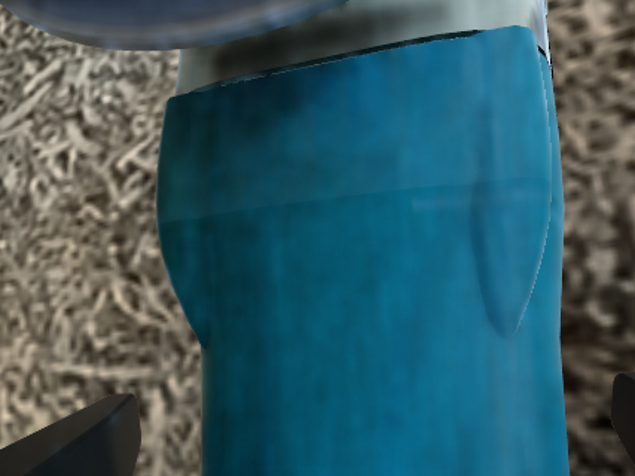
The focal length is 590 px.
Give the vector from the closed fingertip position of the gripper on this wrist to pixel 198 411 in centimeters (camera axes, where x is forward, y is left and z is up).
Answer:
(3.9, 4.0, -1.1)

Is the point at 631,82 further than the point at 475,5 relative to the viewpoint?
Yes

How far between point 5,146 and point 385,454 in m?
0.161

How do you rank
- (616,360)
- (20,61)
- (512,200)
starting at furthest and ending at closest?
(20,61) → (616,360) → (512,200)

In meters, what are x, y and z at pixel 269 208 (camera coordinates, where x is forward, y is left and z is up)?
(0.081, 0.007, 0.004)

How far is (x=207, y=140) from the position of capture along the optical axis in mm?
88

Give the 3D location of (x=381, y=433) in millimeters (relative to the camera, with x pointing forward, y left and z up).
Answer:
(71, -8, -23)

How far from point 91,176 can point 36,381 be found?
0.058 metres

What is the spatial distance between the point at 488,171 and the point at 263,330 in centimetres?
3.6

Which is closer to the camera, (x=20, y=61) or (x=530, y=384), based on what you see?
(x=530, y=384)

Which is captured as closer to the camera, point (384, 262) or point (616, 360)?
point (384, 262)

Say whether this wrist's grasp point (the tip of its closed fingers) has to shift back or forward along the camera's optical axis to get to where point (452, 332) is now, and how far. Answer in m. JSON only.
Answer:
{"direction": "back", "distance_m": 0.036}

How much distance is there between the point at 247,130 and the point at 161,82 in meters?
0.102

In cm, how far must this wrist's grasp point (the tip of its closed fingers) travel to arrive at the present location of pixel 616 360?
5.4

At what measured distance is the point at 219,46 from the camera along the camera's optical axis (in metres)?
0.092

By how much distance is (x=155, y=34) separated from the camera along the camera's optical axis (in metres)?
0.061

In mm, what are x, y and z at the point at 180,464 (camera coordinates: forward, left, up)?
(147, 34, -56)

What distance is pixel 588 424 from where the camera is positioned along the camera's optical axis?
12.2 centimetres

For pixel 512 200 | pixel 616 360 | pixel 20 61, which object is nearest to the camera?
pixel 512 200

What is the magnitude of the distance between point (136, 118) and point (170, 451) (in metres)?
0.093

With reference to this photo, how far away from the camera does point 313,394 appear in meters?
0.075

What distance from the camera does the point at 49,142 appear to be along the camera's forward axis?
177mm

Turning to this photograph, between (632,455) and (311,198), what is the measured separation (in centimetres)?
7.3

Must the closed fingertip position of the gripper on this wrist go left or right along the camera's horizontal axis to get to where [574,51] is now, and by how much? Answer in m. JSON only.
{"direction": "right", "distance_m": 0.049}

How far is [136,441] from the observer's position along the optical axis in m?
0.105

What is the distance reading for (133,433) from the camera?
0.341 feet

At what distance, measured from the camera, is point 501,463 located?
0.229ft
